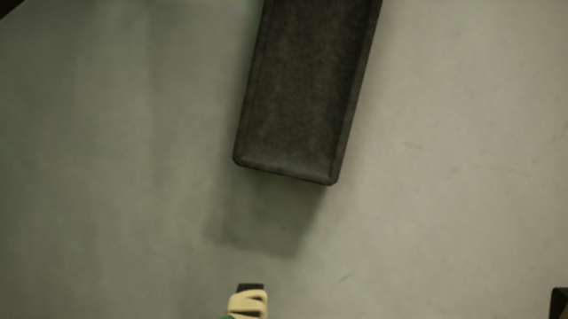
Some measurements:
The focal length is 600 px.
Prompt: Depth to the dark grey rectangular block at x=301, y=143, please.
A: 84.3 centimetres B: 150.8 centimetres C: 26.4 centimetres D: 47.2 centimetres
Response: C

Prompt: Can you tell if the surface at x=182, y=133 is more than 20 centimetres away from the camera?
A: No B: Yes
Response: B

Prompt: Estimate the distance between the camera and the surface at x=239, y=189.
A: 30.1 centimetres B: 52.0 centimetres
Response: A

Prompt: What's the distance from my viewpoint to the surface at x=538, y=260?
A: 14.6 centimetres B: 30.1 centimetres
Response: B

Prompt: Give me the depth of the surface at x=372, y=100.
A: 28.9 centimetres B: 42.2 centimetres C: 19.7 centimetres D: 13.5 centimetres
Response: A

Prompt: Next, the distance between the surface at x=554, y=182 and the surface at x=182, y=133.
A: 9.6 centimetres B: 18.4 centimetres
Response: B

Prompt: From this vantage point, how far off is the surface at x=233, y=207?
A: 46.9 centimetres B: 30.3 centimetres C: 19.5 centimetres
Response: B

